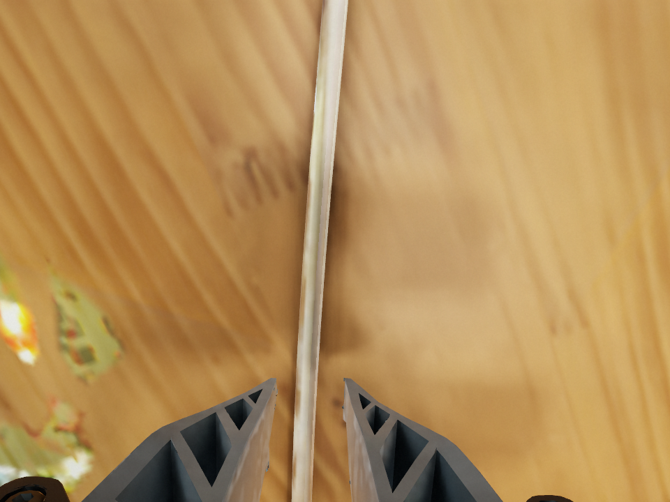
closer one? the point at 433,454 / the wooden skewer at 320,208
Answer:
the point at 433,454
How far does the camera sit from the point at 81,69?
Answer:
~11.1 cm
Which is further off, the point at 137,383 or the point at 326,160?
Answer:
the point at 137,383
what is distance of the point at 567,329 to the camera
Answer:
~13.0 cm
